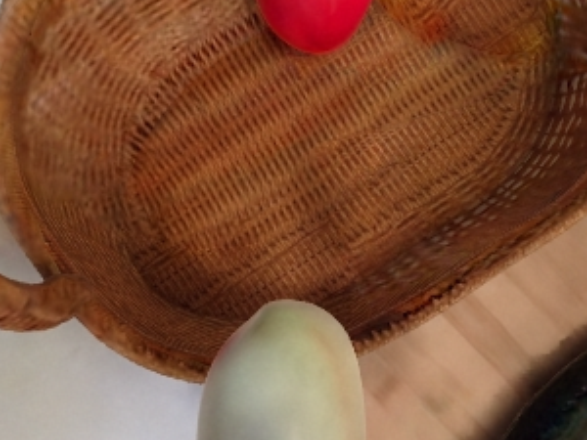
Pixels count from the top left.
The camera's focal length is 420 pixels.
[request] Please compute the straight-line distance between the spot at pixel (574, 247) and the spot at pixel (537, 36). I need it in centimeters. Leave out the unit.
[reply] 14.1
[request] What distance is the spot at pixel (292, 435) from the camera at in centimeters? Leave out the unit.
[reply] 11.4
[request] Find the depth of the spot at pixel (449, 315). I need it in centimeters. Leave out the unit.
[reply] 27.5
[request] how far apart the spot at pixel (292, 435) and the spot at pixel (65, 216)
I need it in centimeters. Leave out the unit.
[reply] 19.6
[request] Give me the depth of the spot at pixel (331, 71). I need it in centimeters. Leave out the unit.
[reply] 27.7
